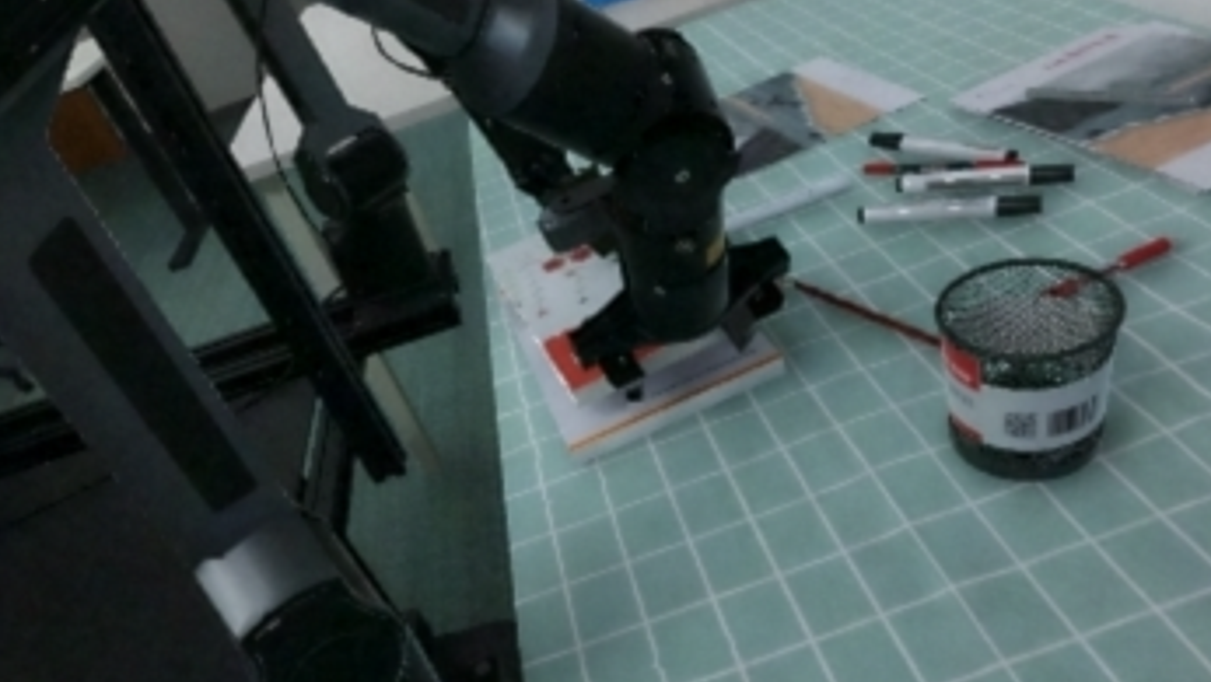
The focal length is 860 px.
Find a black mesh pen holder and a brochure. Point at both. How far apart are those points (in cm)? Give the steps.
Black mesh pen holder: pixel (1023, 435), depth: about 46.9 cm
Brochure: pixel (817, 85), depth: about 99.6 cm
Difference across the image: about 37.8 cm
Depth difference = 99.6 - 46.9 = 52.7 cm
Distance = sqrt(difference across the image^2 + depth difference^2) = sqrt(37.8^2 + 52.7^2) = 64.9 cm
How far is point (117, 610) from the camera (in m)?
0.71
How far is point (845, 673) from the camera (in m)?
0.43
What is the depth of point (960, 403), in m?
0.49
